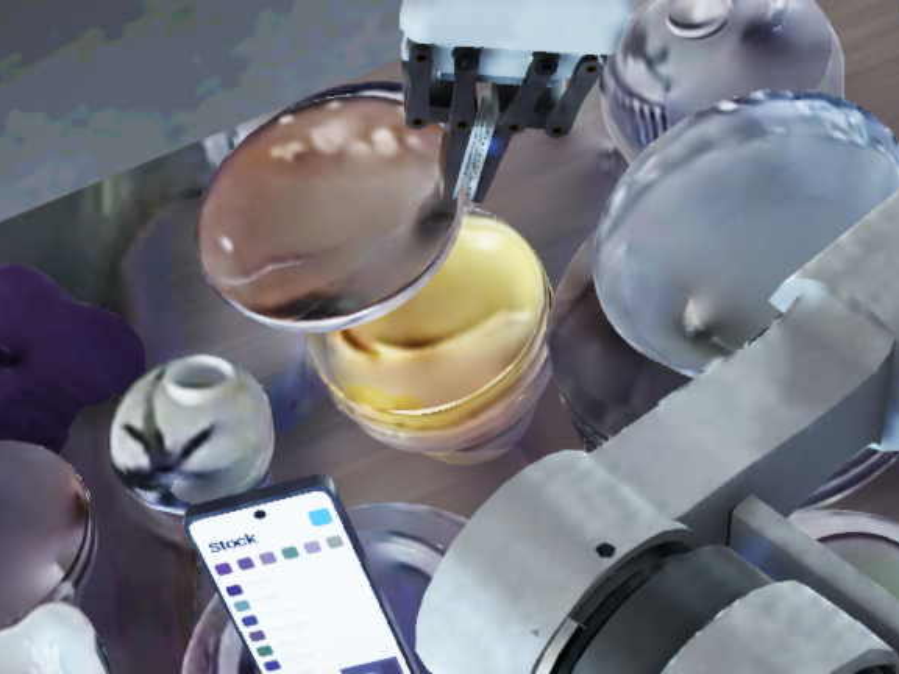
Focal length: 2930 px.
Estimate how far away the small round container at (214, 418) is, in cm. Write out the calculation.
True span ≈ 9.4 cm
Opposite edges: (112, 463), (268, 403)
Apparent span = sqrt((268 - 112)^2 + (463 - 403)^2) = 167 px
Depth = focal length * true span / apparent span = 2930 * 9.4 / 167 = 164.9 cm
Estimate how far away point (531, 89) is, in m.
1.283
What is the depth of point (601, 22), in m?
1.242
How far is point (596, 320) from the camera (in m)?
1.597
